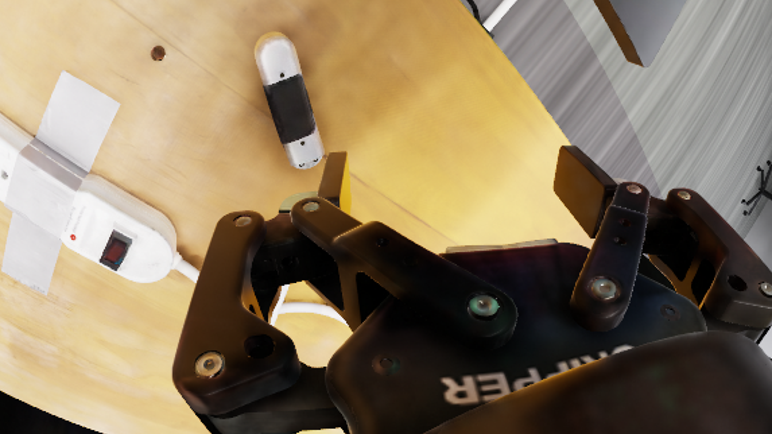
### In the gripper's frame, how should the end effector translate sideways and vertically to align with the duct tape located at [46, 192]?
The in-plane displacement from the gripper axis to the duct tape located at [46, 192] amounts to 24.0 centimetres to the left and 1.8 centimetres down.

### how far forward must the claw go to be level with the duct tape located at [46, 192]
Estimated 1.4 centimetres.

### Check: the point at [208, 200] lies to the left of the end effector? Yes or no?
Yes

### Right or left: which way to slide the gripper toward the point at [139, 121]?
Looks like left.

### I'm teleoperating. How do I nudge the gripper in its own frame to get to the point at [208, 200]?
The fingertips will meet the point at [208, 200] after a gripper-frame move of 15.1 centimetres to the left, 6.1 centimetres down and 7.3 centimetres forward.

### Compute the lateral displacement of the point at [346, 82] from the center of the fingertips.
Roughly 5.0 centimetres to the left for the point at [346, 82].

